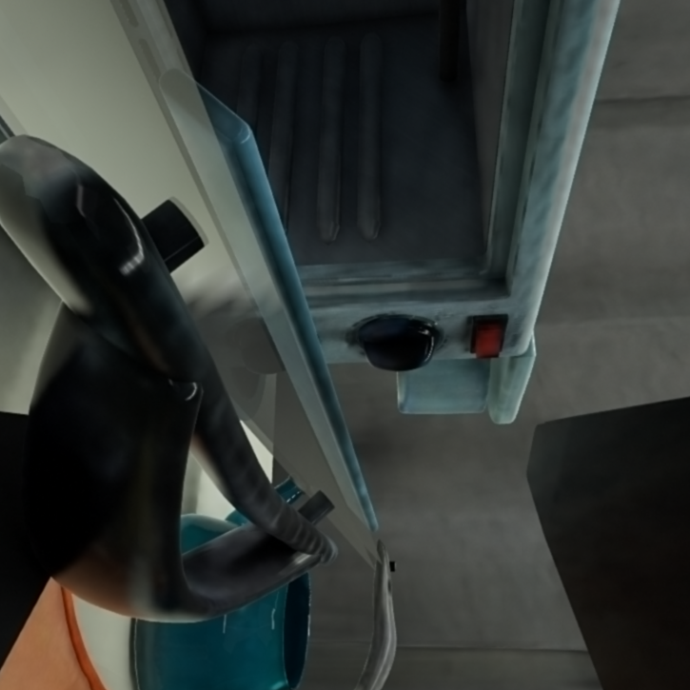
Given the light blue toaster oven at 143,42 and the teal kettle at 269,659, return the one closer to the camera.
the light blue toaster oven

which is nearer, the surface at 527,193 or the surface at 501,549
the surface at 527,193

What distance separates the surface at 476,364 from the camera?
354 millimeters

